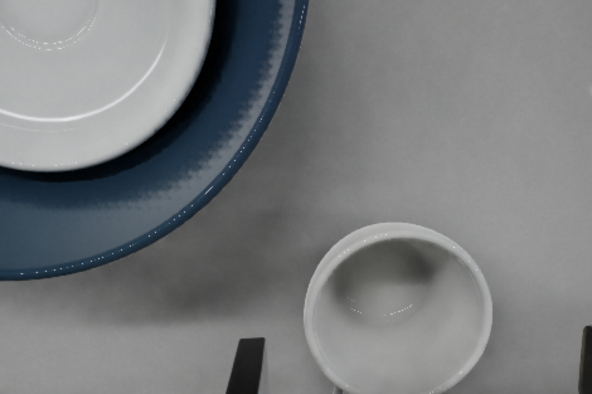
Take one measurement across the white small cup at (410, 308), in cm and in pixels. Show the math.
Physical size ≈ 6.2 cm
Endpoints: (307, 342), (487, 283)
Size in pixels = √((487 - 307)² + (342 - 283)²) = 189 px
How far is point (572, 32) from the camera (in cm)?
21.4
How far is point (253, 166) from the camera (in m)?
0.224
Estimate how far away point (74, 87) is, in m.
0.201
